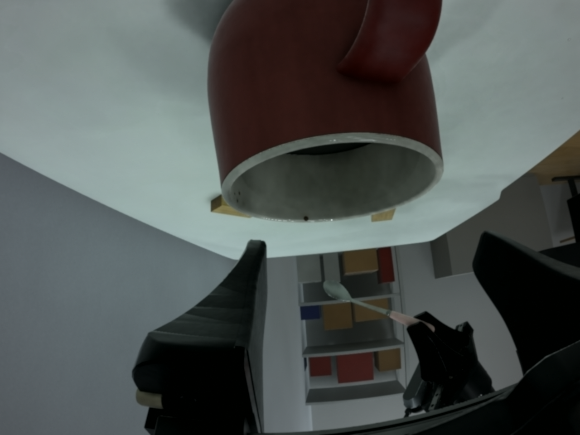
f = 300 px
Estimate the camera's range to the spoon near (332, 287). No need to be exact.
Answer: 0.37 metres
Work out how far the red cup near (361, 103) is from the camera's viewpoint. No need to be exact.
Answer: 0.07 metres
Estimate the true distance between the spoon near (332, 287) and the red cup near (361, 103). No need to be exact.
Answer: 0.32 metres
